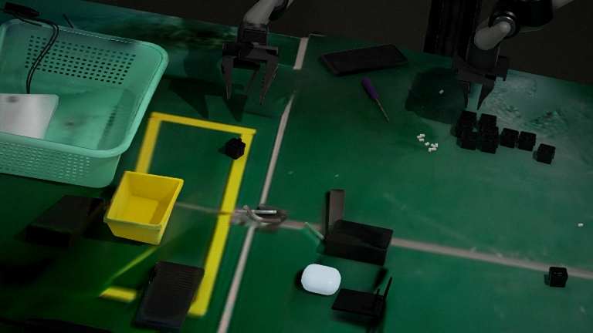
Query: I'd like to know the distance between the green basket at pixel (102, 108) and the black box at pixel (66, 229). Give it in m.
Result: My estimate is 0.41 m.
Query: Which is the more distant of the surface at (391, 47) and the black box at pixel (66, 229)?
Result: The more distant is the surface at (391, 47).
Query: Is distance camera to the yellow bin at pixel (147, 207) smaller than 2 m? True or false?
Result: false
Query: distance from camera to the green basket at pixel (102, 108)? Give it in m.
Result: Roughly 4.34 m.
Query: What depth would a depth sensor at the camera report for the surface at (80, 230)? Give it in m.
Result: It's 4.02 m away.
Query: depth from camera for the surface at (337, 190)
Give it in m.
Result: Approximately 4.20 m.
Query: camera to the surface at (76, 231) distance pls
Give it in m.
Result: It's about 4.01 m away.
